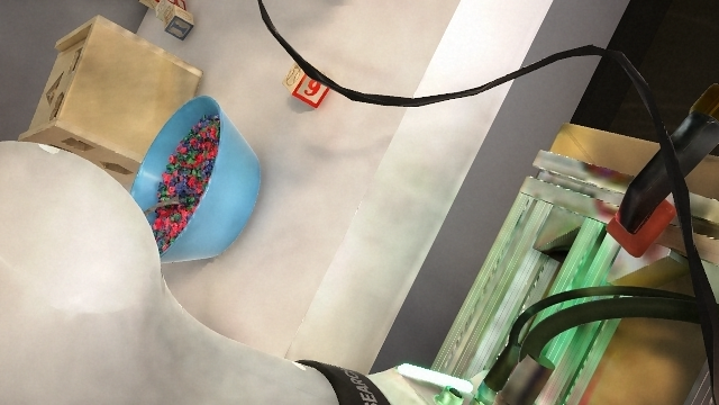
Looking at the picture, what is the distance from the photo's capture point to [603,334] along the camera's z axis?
54.4 cm

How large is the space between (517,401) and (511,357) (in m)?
0.04

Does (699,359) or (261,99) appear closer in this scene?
(699,359)

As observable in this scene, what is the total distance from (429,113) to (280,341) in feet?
0.72

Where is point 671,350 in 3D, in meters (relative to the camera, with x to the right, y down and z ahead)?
(0.203, 0.096, 0.511)

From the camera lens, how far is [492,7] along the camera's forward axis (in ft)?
2.09

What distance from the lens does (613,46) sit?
1780 millimetres

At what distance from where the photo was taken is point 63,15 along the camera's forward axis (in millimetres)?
1190

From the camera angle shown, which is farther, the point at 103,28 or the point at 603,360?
the point at 103,28

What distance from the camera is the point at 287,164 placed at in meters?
0.73

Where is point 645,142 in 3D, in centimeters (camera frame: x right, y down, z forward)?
(21.5, -4.5, 59.1)

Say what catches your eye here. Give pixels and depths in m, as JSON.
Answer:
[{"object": "letter block", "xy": [180, 25], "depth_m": 1.055}]

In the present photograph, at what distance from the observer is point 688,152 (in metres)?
0.48

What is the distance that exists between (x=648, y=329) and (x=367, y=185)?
23.2cm

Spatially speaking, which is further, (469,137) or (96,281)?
(469,137)

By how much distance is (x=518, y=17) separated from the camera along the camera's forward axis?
0.66m

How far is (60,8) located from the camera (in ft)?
3.89

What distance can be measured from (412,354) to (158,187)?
1027 mm
